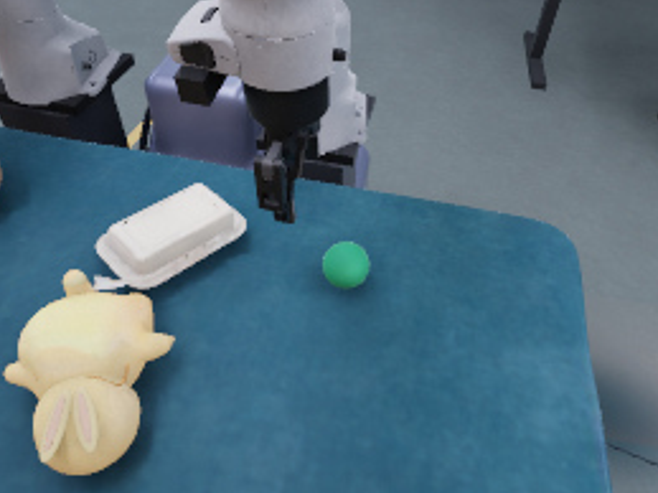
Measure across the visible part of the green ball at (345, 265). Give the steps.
Physical span ≈ 6.2 cm
Edge pixels: (345, 241), (345, 289)
Apparent span = 289 − 241 = 48 px
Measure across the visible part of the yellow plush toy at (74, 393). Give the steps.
Physical span ≈ 21.3 cm
Edge pixels: (45, 462), (123, 279)
Apparent span = √((123 − 45)² + (462 − 279)²) = 199 px
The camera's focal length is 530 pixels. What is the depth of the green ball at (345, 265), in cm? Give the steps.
Depth = focal length × physical span / apparent span = 530 × 6.2 / 48 = 68.5 cm
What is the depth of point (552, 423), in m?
0.601
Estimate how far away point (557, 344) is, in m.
0.678
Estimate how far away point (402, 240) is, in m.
0.787
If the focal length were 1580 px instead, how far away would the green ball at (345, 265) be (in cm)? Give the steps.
Depth = focal length × physical span / apparent span = 1580 × 6.2 / 48 = 204.1 cm
